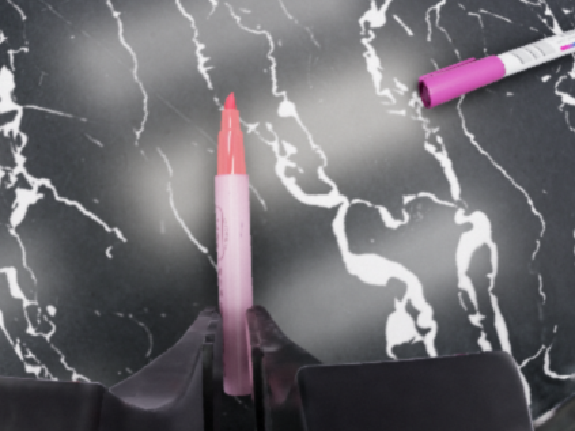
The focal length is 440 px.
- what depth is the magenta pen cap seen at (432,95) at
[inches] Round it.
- Depth: 6 in.
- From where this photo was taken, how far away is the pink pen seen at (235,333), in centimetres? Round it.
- The pink pen seen at (235,333) sits about 14 cm away.
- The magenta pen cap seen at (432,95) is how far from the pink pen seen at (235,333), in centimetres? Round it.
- roughly 11 cm
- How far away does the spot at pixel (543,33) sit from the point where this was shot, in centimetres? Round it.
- Close to 18 cm.
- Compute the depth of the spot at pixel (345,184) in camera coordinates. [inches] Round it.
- About 7 in from the camera.
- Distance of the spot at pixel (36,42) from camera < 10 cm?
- No.
